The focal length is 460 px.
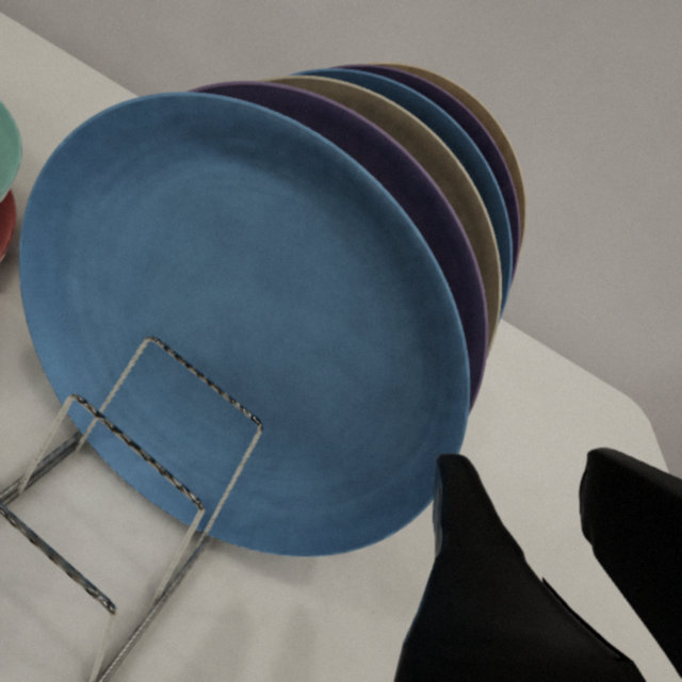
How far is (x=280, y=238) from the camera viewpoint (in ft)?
0.593

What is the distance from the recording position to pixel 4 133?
0.259m

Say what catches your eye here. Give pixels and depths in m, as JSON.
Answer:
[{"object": "plate rack", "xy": [80, 439], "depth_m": 0.240}]

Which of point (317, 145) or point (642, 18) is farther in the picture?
point (642, 18)

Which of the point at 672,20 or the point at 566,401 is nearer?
the point at 672,20

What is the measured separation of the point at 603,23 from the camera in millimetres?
364

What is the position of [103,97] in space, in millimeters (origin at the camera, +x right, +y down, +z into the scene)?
(-225, -232, 436)

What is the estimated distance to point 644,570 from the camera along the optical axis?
92mm

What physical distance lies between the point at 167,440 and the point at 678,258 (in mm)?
517

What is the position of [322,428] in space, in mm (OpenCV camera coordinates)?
(-9, 41, 214)

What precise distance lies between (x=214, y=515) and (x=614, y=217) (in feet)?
1.516

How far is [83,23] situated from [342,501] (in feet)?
1.649

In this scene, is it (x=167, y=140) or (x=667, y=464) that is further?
(x=667, y=464)

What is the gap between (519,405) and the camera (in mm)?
463

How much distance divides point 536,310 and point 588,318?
0.196ft

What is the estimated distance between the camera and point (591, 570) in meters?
0.371

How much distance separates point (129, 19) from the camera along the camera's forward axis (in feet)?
1.404

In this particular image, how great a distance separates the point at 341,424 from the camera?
8.22 inches
